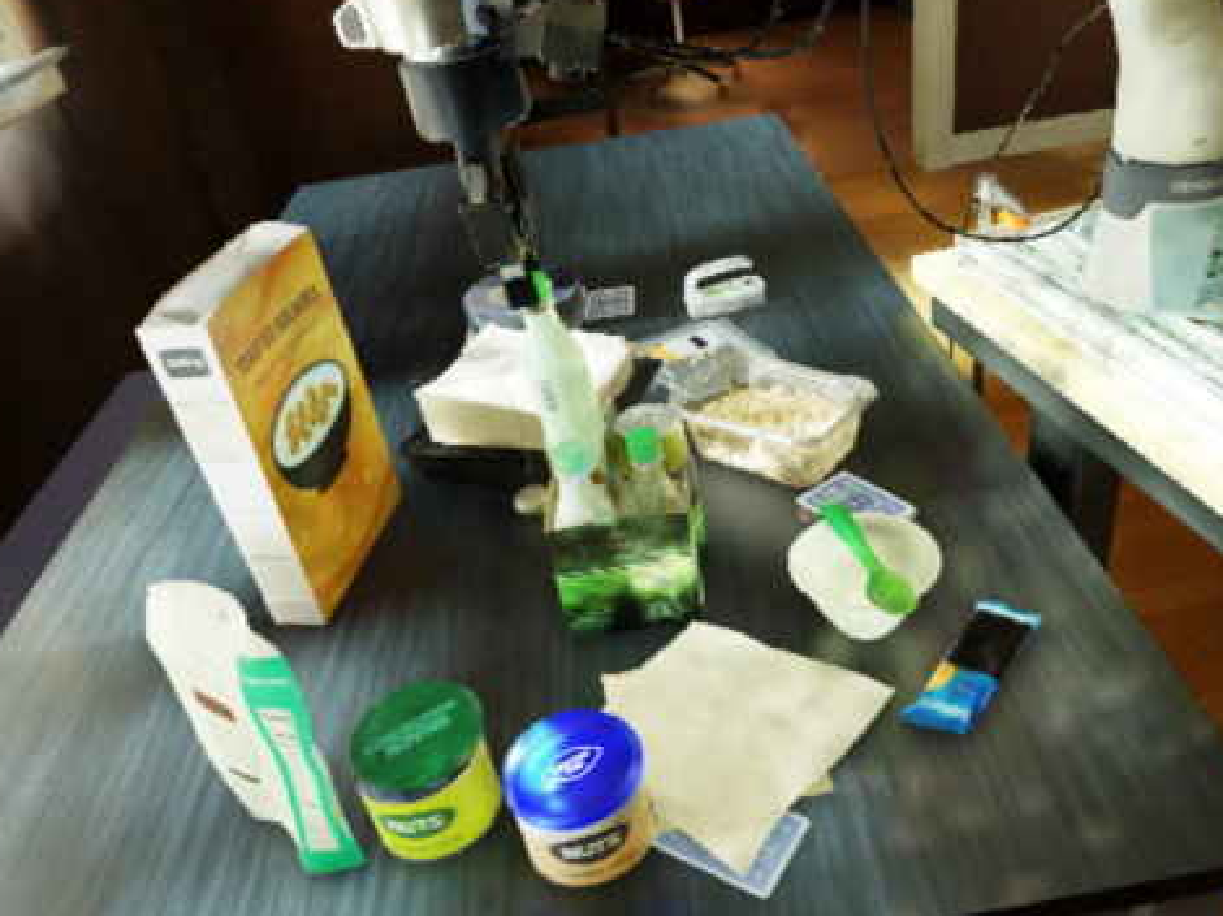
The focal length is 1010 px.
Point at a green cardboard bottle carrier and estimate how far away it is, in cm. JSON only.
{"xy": [602, 571], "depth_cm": 79.2}
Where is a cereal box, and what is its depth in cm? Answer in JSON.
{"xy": [266, 422], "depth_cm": 80.0}
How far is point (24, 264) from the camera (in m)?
1.964
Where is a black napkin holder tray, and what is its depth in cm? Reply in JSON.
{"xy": [430, 456], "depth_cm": 101.4}
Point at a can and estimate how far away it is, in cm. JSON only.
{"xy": [438, 823], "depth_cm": 65.0}
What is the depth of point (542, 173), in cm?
189.2
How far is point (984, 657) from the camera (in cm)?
74.3
